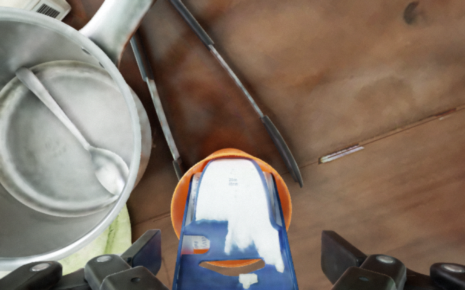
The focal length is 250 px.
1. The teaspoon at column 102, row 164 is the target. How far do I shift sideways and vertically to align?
left: 12.0cm, up: 3.9cm
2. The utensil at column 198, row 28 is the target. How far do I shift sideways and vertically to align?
left: 3.2cm, up: 15.0cm
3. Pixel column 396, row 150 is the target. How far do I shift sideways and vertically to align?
right: 15.7cm, up: 5.2cm
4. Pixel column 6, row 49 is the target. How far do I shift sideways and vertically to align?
left: 16.4cm, up: 12.3cm
